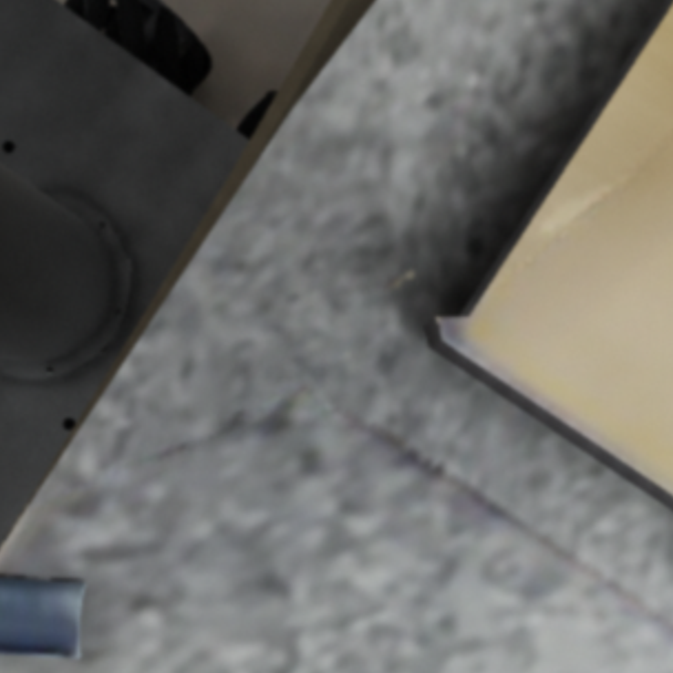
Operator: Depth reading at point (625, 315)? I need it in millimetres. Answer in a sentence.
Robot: The estimated depth of point (625, 315) from the camera is 127 millimeters.
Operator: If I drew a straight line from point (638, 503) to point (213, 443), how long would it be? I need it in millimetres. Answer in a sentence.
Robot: The Euclidean distance from point (638, 503) to point (213, 443) measures 74 millimeters.
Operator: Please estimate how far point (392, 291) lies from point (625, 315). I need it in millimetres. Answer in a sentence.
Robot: Measured point to point, point (392, 291) and point (625, 315) are 39 millimeters apart.
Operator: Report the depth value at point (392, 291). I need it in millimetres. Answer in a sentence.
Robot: Along the camera's viewing axis, point (392, 291) is 146 millimeters out.
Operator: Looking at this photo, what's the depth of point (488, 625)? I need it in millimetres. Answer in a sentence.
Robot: The photo places point (488, 625) at a depth of 142 millimeters.
